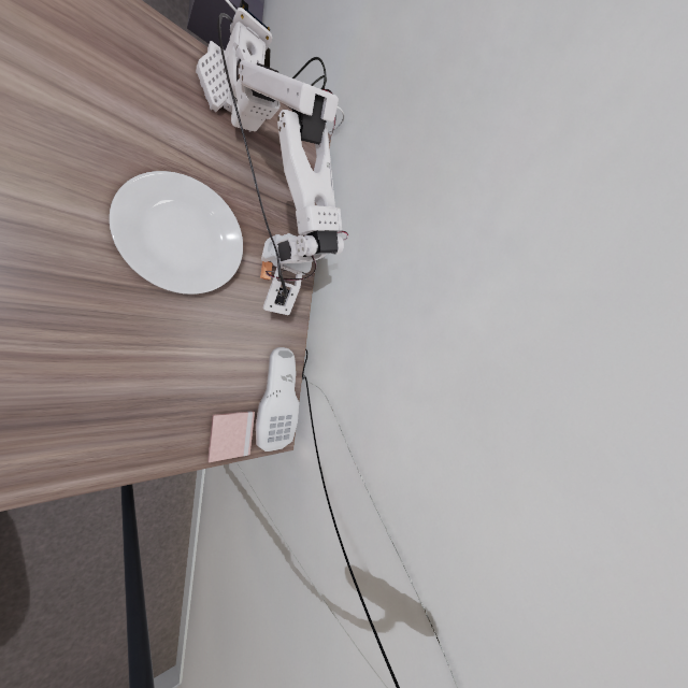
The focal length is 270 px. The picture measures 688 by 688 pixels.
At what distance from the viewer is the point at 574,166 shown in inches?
10.63

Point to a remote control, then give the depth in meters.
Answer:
[270, 412], 0.530 meters

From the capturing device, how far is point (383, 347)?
0.441m

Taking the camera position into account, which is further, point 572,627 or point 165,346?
point 165,346

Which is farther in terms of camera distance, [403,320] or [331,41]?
[331,41]

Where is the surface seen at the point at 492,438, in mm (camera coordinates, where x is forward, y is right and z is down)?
(308, 168, 106)

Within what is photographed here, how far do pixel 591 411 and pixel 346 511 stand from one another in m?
0.394

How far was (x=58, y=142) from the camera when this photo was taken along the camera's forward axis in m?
0.333

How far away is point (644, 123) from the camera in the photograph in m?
0.235

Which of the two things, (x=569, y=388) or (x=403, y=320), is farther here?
(x=403, y=320)

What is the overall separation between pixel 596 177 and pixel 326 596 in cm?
71.9

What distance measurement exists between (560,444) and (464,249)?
0.240m

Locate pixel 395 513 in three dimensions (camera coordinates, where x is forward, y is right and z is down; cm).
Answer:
(40.0, 7.5, 24.9)

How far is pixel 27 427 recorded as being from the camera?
341 millimetres

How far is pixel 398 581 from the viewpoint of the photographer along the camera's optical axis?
38.7 centimetres

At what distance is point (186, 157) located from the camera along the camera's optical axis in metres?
0.418

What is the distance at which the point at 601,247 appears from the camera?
250 millimetres

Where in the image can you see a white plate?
[155,214]

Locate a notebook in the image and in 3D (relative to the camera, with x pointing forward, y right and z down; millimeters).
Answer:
(231, 441), at (501, -207, 179)

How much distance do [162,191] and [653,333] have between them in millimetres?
583
